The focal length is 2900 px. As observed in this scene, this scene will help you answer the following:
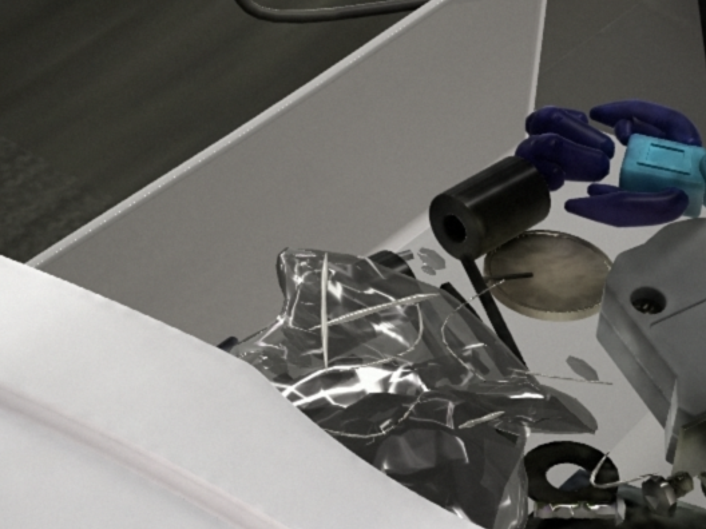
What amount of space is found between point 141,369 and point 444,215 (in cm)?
11.8

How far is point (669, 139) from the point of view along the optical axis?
485mm

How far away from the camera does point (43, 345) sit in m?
0.362

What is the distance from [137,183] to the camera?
2.006 meters

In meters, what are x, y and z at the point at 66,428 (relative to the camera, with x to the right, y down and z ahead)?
(-0.035, 0.020, 0.353)

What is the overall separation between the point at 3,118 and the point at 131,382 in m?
1.719

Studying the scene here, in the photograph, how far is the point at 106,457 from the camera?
1.150 feet

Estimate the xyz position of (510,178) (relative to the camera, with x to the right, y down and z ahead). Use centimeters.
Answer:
(2.5, -1.4, 46.9)

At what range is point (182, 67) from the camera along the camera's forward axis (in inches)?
83.04

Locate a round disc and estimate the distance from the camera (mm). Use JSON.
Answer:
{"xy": [566, 267], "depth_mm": 467}

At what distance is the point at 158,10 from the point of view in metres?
2.163

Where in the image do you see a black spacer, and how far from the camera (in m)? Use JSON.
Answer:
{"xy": [506, 201], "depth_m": 0.466}

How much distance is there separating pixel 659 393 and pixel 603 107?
0.070 m

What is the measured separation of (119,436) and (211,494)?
0.048ft

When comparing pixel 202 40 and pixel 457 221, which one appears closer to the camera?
pixel 457 221

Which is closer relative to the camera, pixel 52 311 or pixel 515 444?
pixel 52 311

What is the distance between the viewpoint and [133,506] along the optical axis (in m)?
0.344

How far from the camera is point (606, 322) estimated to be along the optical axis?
0.447 metres

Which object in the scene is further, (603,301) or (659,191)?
(659,191)
